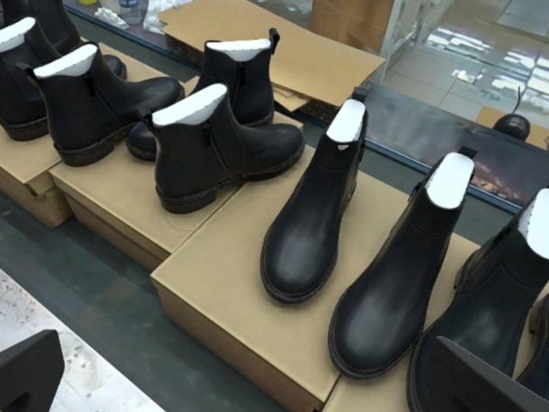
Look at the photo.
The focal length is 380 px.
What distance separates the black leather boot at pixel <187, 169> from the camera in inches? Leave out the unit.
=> 19.5
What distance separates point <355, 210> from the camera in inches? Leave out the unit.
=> 22.4
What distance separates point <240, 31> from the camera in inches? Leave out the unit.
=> 39.3
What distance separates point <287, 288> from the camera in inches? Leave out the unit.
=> 17.3
